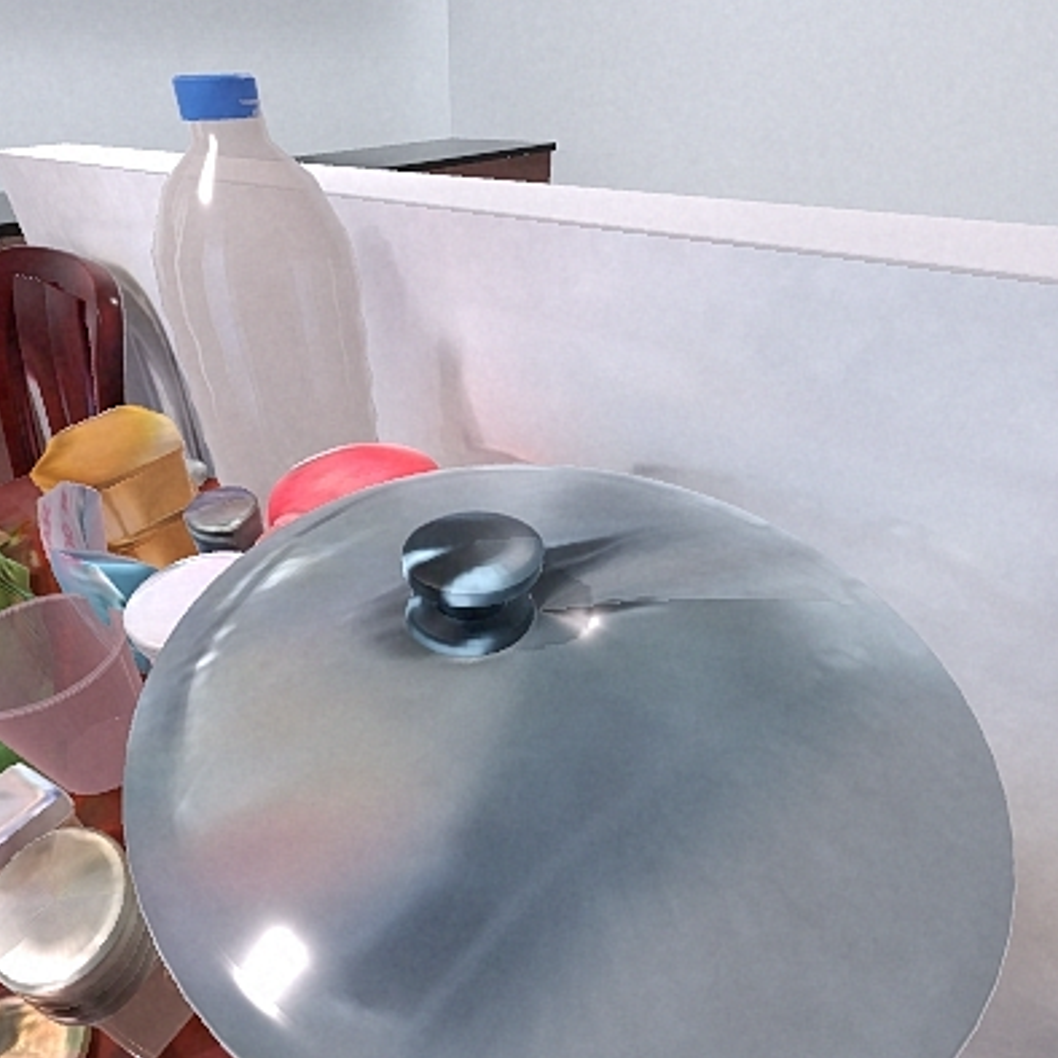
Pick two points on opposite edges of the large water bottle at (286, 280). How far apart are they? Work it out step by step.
Actual span ≈ 13.1 cm
Opposite edges: (167, 319), (354, 259)
Span in the image = √((354 − 167)² + (319 − 259)²) = 196 px
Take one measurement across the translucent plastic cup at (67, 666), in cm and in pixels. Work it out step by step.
Actual span ≈ 8.7 cm
Opposite edges: (13, 748), (99, 618)
Span in the image = √((99 − 13)² + (748 − 618)²) = 156 px
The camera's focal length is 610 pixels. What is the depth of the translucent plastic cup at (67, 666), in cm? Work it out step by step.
Distance from the camera = focal length × actual span ÷ span in the image = 610 × 8.7 ÷ 156 = 34.0 cm
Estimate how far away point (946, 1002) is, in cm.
14.4
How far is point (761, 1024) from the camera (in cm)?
13.8
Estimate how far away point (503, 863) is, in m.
0.159
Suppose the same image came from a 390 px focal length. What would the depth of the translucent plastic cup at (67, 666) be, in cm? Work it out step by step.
Distance from the camera = focal length × actual span ÷ span in the image = 390 × 8.7 ÷ 156 = 21.7 cm
